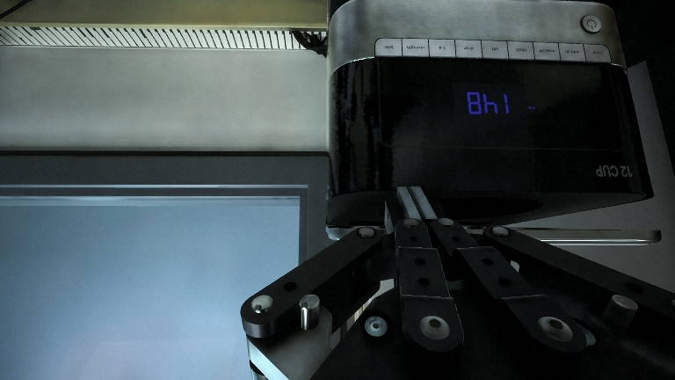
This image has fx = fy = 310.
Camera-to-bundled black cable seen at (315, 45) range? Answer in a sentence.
The bundled black cable seen at (315, 45) lies at roughly 53.7 centimeters from the camera.
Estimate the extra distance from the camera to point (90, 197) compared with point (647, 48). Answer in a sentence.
With point (647, 48) set to zero depth, point (90, 197) sits at 17.7 centimeters.
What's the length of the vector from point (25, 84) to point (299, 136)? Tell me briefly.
As the crow flies, point (25, 84) to point (299, 136) is 50.3 centimeters.
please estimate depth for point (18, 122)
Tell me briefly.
Along the camera's viewing axis, point (18, 122) is 54.5 centimeters out.
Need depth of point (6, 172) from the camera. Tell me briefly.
The depth of point (6, 172) is 50.4 centimeters.
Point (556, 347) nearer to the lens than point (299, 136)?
Yes
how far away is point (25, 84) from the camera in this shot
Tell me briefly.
Measured from the camera, point (25, 84) is 56.1 centimeters away.
